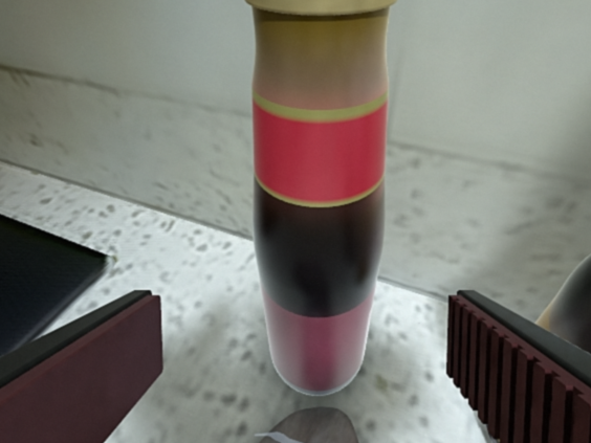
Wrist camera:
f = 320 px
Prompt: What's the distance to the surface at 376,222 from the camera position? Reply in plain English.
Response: The range from the camera to the surface at 376,222 is 9.8 cm.

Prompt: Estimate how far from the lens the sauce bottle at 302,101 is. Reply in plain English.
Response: The distance from the camera to the sauce bottle at 302,101 comes out to 6.9 cm.

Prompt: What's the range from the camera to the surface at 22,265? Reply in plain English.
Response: The surface at 22,265 sits 24.6 cm from the camera.

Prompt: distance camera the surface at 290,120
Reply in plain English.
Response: In this image, the depth of the surface at 290,120 is roughly 7.3 cm.

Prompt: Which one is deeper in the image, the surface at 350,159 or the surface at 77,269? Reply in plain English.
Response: Comparing how far the surface at 77,269 and the surface at 350,159 are from the camera, the farther is the surface at 77,269.

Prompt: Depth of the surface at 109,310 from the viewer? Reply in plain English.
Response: The distance between the lens and the surface at 109,310 is 7.5 cm.

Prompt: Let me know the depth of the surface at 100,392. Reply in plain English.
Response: The surface at 100,392 appears at a camera distance of 6.5 cm.

